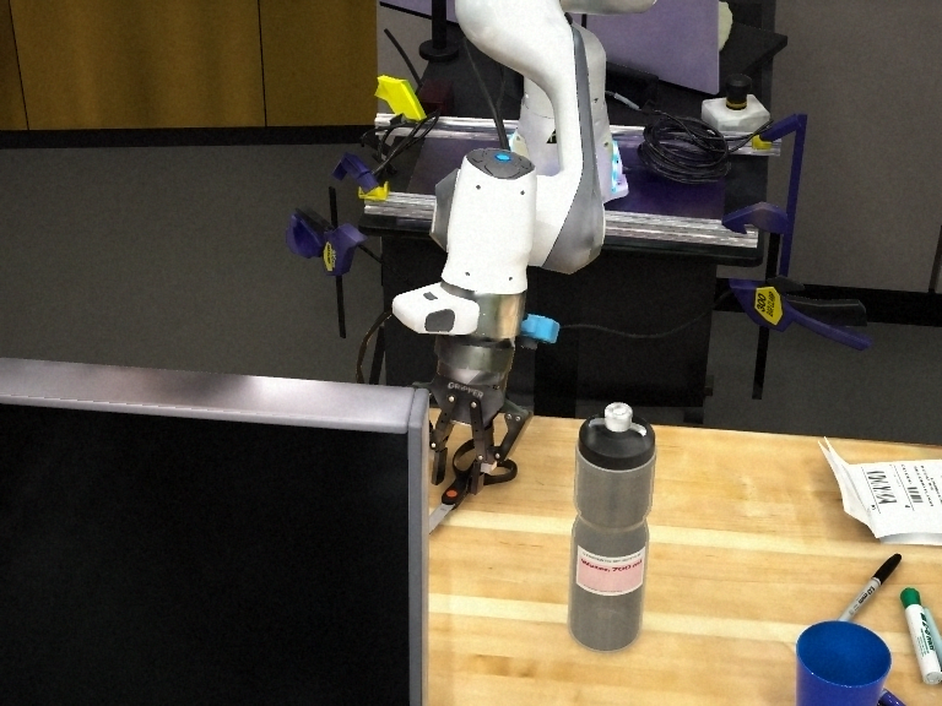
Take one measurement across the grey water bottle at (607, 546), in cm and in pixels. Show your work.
Real size ≈ 7.2 cm
Edges: (570, 544), (648, 550)
Size in pixels = √((648 − 570)² + (550 − 544)²) = 78 px
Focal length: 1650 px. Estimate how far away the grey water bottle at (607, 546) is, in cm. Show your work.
Depth = focal length × real size / size in pixels = 1650 × 7.2 / 78 = 152.3 cm
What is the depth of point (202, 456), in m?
0.698
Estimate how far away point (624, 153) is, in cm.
249.2
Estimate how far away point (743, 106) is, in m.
2.514
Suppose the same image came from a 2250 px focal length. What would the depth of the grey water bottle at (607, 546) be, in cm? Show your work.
Depth = focal length × real size / size in pixels = 2250 × 7.2 / 78 = 207.7 cm
